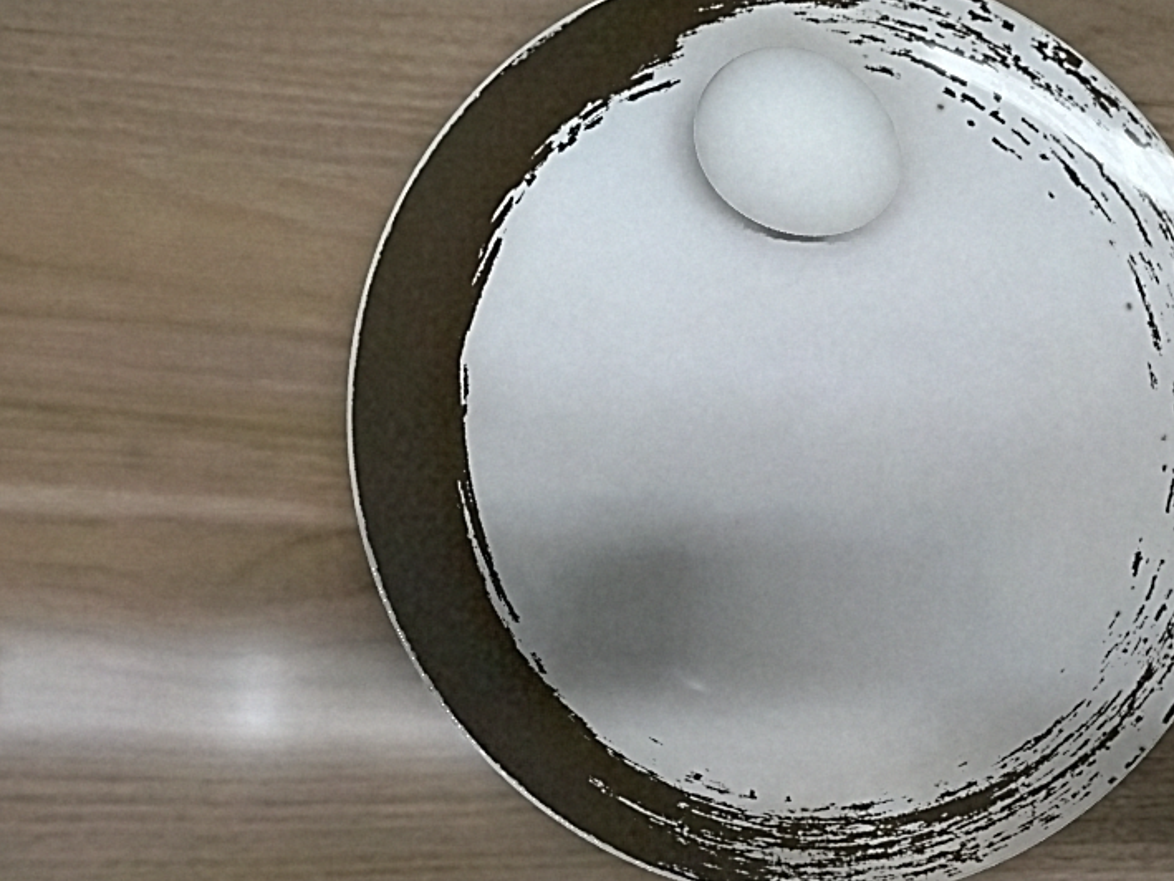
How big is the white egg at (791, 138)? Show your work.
Physical size ≈ 5.6 cm
Edges: (702, 94), (895, 191)
Apparent size = √((895 − 702)² + (191 − 94)²) = 216 px
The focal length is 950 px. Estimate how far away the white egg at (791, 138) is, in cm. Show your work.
Depth = focal length × physical size ÷ apparent size = 950 × 5.6 ÷ 216 = 24.6 cm
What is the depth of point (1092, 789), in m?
0.266
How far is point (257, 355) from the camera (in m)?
0.256
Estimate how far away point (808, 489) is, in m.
0.272
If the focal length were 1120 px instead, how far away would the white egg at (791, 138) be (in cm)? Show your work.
Depth = focal length × physical size ÷ apparent size = 1120 × 5.6 ÷ 216 = 29.0 cm
